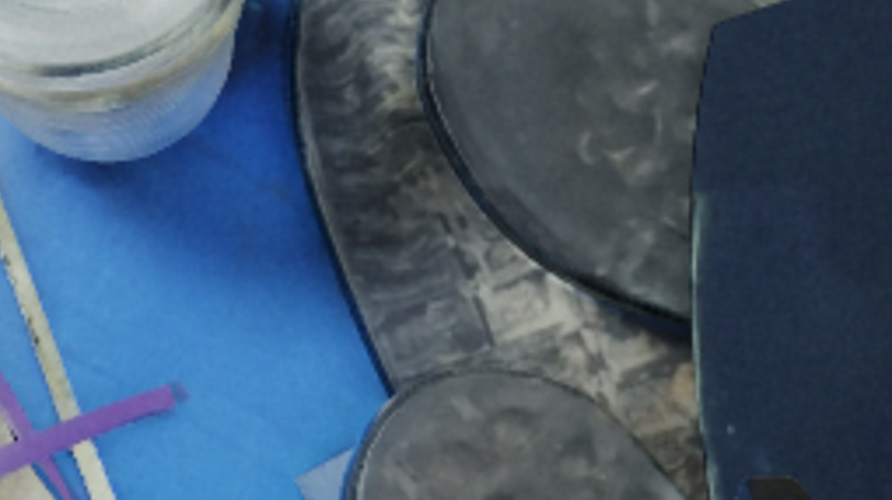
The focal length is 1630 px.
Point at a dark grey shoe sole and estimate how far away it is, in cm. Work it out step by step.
Location: (561, 131)
Endpoints: (416, 62), (695, 125)
Span in the image = sqrt((695 - 416)**2 + (125 - 62)**2) = 286 px
Real span ~ 7.3 cm
Distance = focal length * real span / span in the image = 1630 * 7.3 / 286 = 41.6 cm
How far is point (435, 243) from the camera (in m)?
0.414
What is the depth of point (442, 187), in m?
0.417
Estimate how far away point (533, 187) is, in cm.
40.1
